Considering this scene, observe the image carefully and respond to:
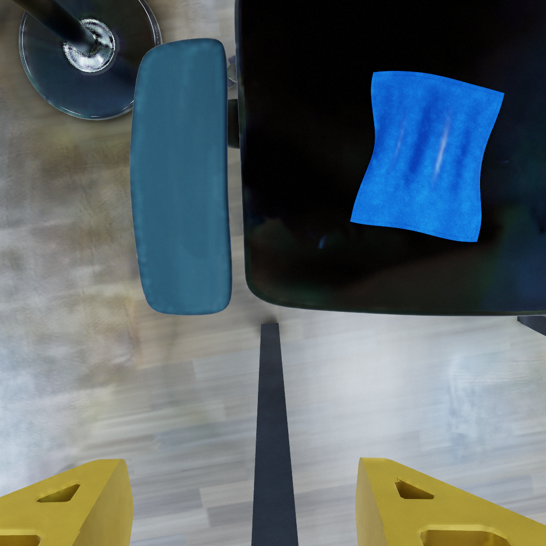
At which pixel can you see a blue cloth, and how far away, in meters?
(446, 112), 0.688 meters

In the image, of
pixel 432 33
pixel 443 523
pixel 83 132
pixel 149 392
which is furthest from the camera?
pixel 149 392

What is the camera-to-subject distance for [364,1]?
681mm

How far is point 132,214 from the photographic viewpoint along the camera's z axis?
502 mm

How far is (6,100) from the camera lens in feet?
4.02

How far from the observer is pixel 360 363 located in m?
1.32

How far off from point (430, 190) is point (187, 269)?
1.195 ft

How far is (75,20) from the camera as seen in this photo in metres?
1.02

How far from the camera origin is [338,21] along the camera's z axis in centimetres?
68.2

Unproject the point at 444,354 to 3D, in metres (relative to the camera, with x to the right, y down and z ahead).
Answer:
(0.422, 0.200, 1.322)

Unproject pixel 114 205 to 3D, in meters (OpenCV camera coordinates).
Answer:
(-0.372, -0.158, 1.261)

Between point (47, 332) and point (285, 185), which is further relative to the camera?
point (47, 332)

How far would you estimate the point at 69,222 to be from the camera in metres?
1.27

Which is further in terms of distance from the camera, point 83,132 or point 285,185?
point 83,132

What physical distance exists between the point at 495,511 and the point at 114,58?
1.27 metres

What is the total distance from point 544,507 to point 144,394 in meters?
1.06

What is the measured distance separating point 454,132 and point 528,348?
32.67 inches

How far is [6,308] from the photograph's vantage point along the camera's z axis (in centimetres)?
129.4
